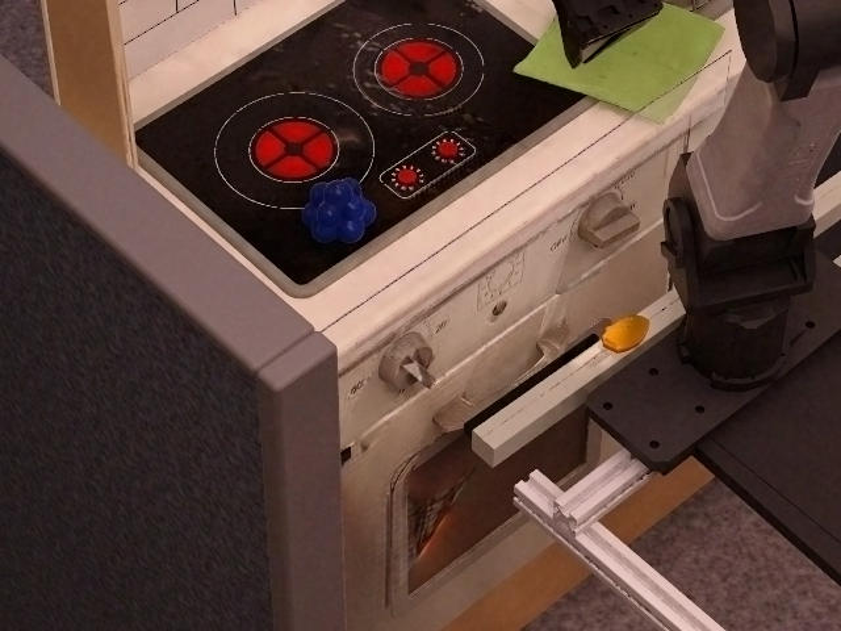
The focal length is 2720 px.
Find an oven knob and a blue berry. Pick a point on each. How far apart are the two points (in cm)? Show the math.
Oven knob: pixel (401, 367), depth ≈ 178.3 cm
Blue berry: pixel (337, 204), depth ≈ 175.7 cm
Offset in the image plane ≈ 11.4 cm
Depth offset = 178.3 - 175.7 = 2.6 cm
Straight-line distance = sqrt(offset in the image plane^2 + depth offset^2) = sqrt(11.4^2 + 2.6^2) = 11.7 cm
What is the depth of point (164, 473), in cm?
160.3
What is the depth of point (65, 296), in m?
1.57
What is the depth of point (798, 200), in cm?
156.0
